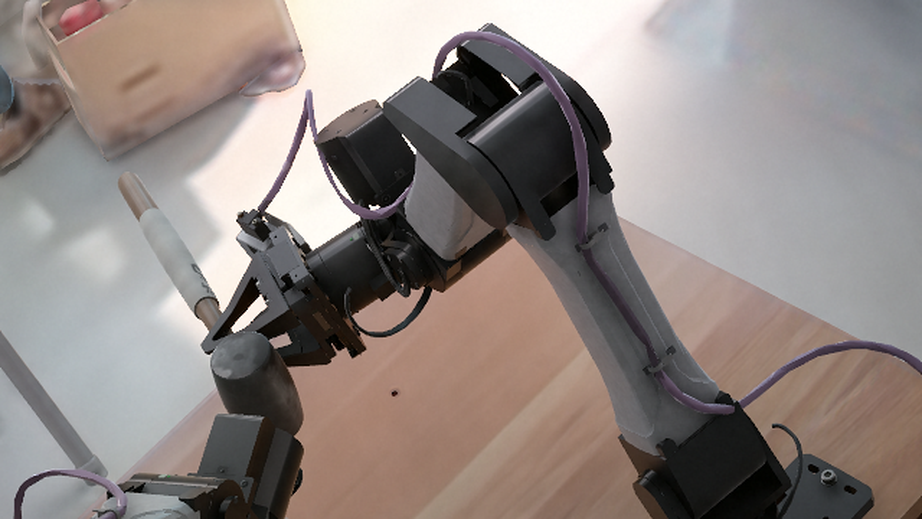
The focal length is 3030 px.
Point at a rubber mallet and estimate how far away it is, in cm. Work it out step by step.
Position in the image: (241, 368)
Edge pixels: (222, 402), (287, 369)
Apparent span = √((287 - 222)² + (402 - 369)²) = 73 px
True span ≈ 5.3 cm
Depth = focal length × true span / apparent span = 3030 × 5.3 / 73 = 220.0 cm
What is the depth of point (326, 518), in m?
2.315
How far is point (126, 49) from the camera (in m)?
3.706
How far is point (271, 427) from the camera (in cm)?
203.5
